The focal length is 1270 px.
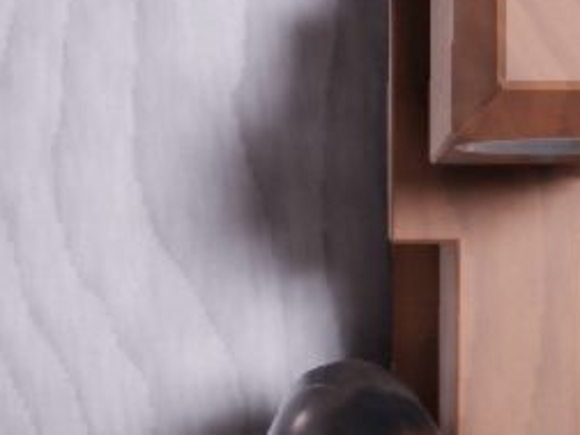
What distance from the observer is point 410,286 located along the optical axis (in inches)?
4.69

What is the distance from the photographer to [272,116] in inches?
4.92

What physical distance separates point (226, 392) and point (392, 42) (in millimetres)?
43

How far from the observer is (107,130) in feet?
0.412

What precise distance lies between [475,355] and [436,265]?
0.021 meters

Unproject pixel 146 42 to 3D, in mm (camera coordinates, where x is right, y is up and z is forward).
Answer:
(-14, 17, 126)

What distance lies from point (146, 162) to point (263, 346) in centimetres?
2.1

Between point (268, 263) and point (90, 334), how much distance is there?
1.9 cm

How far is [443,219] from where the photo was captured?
0.097 m

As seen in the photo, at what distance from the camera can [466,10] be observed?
7.2cm

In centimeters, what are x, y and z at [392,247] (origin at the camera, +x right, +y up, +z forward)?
(1.0, -0.3, 12.4)

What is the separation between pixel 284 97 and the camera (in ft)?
0.410

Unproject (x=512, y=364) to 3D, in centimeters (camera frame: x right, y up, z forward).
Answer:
(1.7, -1.1, 9.6)

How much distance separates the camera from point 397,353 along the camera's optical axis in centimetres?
12.0

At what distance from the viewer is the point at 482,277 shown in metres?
0.096

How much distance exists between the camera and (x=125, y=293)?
0.409 feet
